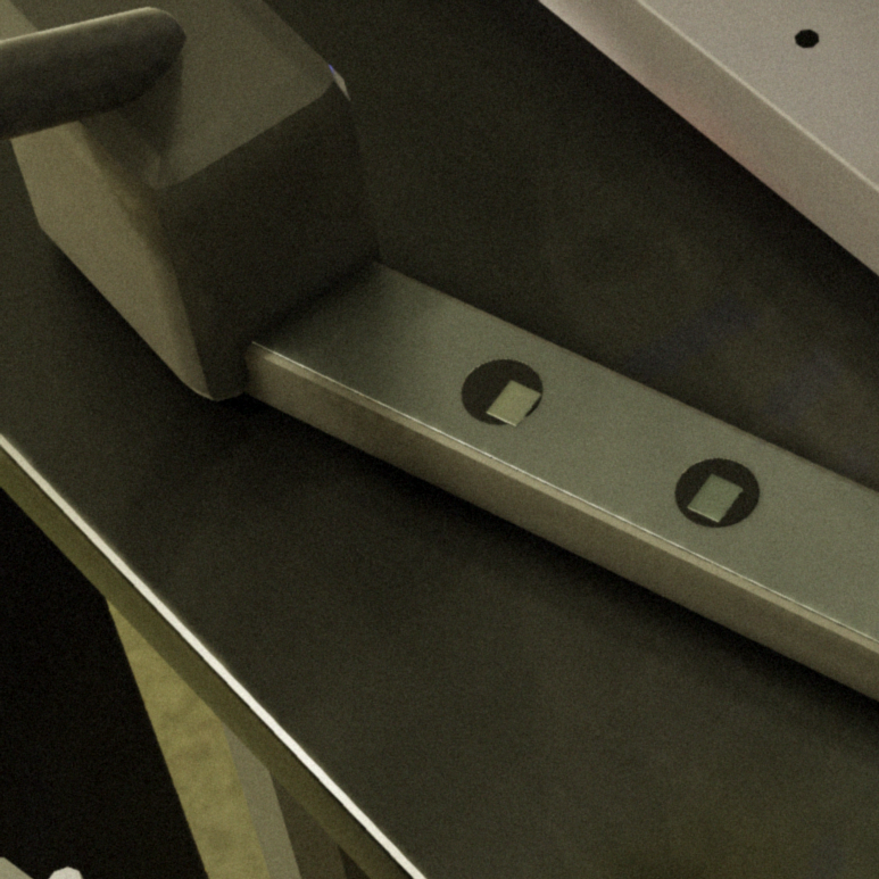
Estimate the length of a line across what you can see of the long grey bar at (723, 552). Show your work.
True size ≈ 3.5 cm
Opposite edges: (695, 612), (776, 445)
Apparent size = √((776 − 695)² + (612 − 445)²) = 186 px
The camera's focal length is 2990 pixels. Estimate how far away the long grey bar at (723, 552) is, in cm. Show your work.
Depth = focal length × true size / apparent size = 2990 × 3.5 / 186 = 56.3 cm
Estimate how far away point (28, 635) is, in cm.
81.2
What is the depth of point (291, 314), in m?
0.588
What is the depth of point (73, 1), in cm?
56.9
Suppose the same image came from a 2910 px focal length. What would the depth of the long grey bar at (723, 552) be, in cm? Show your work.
Depth = focal length × true size / apparent size = 2910 × 3.5 / 186 = 54.8 cm
